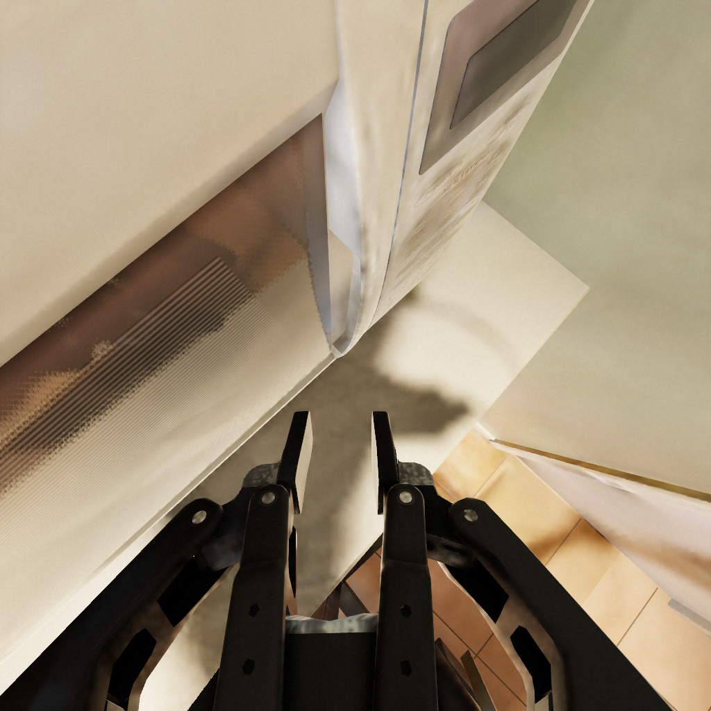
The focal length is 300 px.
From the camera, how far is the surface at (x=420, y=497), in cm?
9.3 cm
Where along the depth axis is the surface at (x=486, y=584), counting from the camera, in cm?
9.3 cm
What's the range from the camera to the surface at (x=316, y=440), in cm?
31.1 cm
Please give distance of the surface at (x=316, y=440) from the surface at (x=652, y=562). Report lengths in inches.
52.8 in
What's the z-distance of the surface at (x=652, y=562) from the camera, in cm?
97.4 cm
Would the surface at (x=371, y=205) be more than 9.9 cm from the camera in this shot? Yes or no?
no
